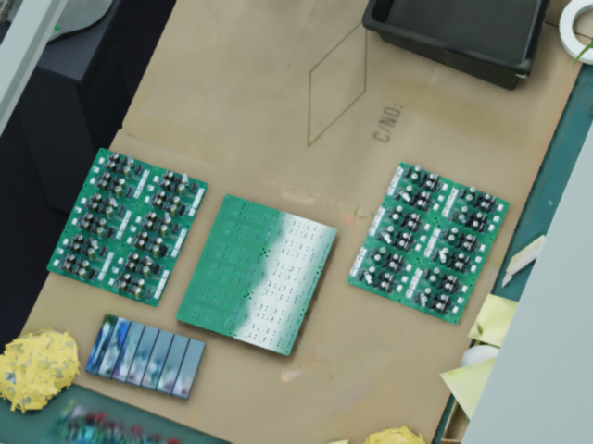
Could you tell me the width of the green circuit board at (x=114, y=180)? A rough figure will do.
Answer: roughly 0.2 m
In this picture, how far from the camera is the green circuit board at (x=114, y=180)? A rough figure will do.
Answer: roughly 4.1 m
